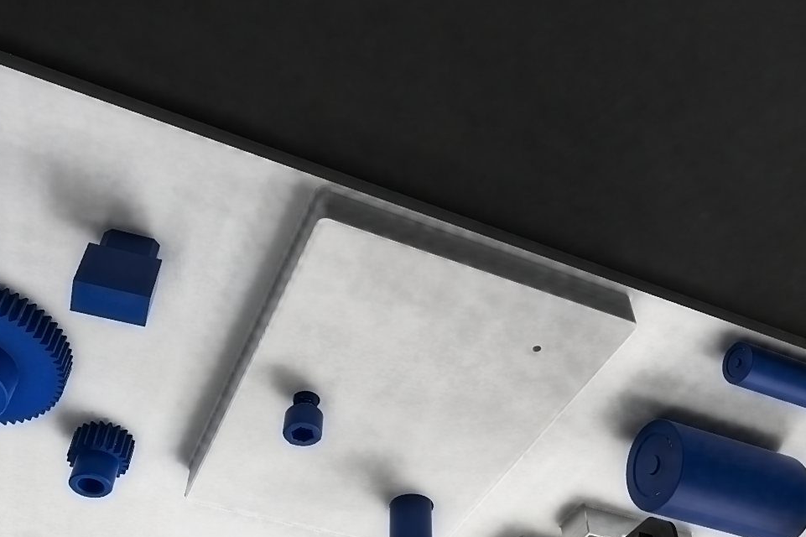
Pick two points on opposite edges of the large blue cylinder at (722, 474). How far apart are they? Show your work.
Actual span ≈ 3.3 cm
Edges: (707, 527), (733, 439)
Apparent span = √((733 - 707)² + (527 - 439)²) = 92 px
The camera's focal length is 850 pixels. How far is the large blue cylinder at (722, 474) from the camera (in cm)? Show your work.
Depth = focal length × actual span / apparent span = 850 × 3.3 / 92 = 30.5 cm
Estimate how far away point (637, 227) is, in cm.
26.2
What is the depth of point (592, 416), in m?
0.31
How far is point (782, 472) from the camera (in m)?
0.30
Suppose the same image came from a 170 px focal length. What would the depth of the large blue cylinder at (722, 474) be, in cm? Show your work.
Depth = focal length × actual span / apparent span = 170 × 3.3 / 92 = 6.1 cm
